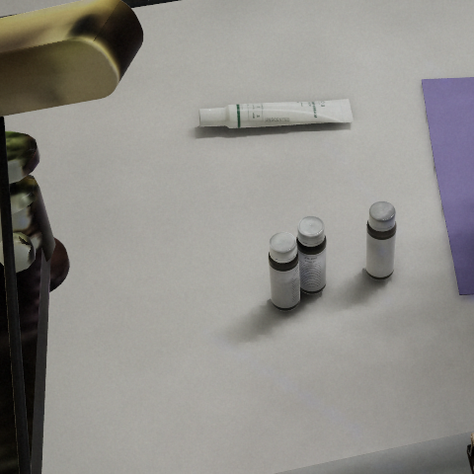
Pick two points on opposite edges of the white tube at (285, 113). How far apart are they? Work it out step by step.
True size ~ 10.9 cm
Endpoints: (237, 116), (351, 110)
Size in pixels = sqrt((351 - 237)**2 + (116 - 110)**2) = 114 px
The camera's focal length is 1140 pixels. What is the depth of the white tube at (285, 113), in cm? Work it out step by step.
Distance = focal length * true size / size in pixels = 1140 * 10.9 / 114 = 109.0 cm
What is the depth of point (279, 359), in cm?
90.5
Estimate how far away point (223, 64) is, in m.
1.128
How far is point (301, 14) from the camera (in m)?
1.175
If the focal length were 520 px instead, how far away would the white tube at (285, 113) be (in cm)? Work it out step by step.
Distance = focal length * true size / size in pixels = 520 * 10.9 / 114 = 49.7 cm
